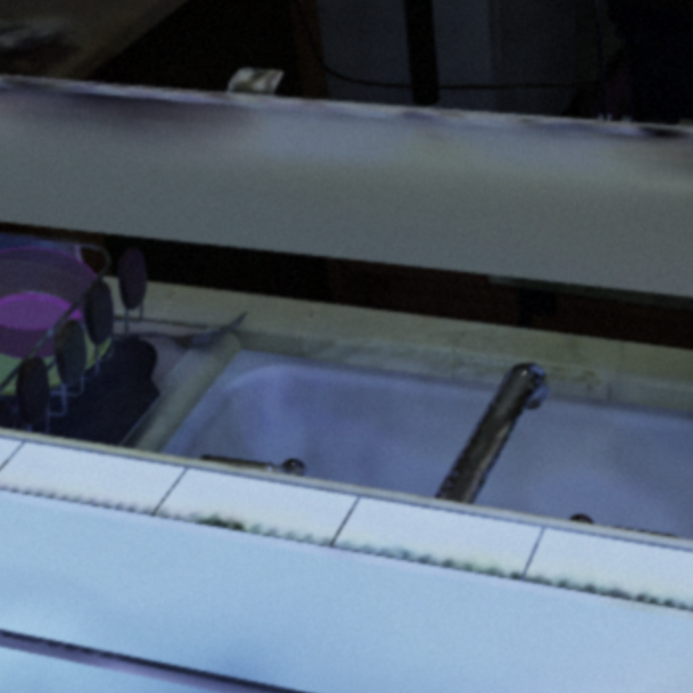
Comparing how far the point at (322, 320) and the faucet spout seen at (475, 455) are from the camera, the nearer is the faucet spout seen at (475, 455).
The distance from the camera to the point at (419, 2) is 1.88 m.
Of the point at (112, 374) and the point at (209, 8), the lower depth value goes to the point at (112, 374).
The real-world distance between the faucet spout seen at (475, 455) and the point at (678, 473) is approximately 0.43 m.
The photo places the point at (141, 267) at a depth of 1.45 m.
The range from the camera to the point at (499, 582) is 0.83 m.
The distance between the lens and the point at (678, 473) is 1.43 m.
